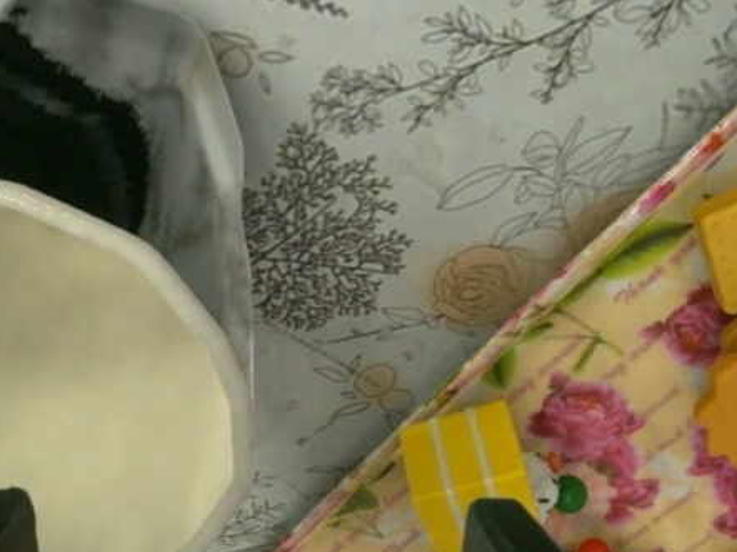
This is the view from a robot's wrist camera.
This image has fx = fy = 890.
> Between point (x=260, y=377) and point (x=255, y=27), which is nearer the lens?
point (x=255, y=27)
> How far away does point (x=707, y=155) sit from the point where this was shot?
approx. 215 mm
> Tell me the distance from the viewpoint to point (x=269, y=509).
approx. 289 mm
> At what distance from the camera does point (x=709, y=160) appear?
approx. 223 mm
